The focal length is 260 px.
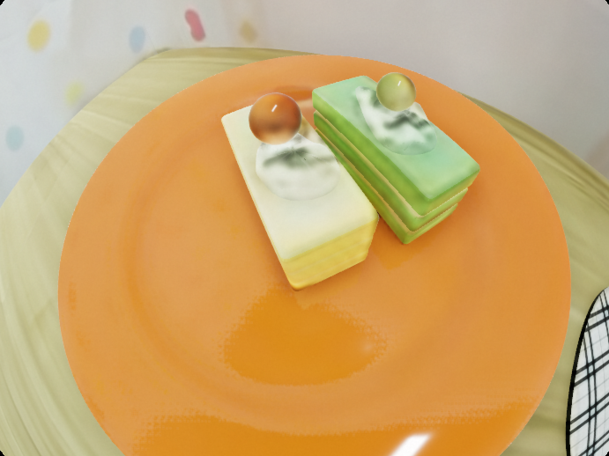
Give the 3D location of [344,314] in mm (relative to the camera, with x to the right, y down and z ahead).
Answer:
(12, 27, 78)

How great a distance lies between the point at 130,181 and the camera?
4.17 inches

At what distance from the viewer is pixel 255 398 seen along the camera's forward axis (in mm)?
64

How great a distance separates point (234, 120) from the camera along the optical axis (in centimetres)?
8.7

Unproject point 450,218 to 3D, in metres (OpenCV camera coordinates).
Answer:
(0.058, -0.004, 0.091)

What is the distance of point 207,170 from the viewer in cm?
11.4

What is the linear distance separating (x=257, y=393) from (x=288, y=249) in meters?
0.046

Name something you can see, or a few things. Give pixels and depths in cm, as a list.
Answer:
- yellow pastry (290,160): 6.6 cm
- green pastry (403,184): 7.1 cm

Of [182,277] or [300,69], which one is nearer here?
[182,277]

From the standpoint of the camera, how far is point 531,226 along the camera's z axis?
7.5 centimetres

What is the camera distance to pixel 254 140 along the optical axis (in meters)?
0.080

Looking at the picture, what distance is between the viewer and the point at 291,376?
0.069 metres

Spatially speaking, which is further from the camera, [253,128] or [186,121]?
[186,121]

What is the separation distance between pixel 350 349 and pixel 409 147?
0.207 ft

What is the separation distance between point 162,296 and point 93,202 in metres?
0.064

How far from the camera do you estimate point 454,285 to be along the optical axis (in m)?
0.078

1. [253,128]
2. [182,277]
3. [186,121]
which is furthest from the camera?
[186,121]
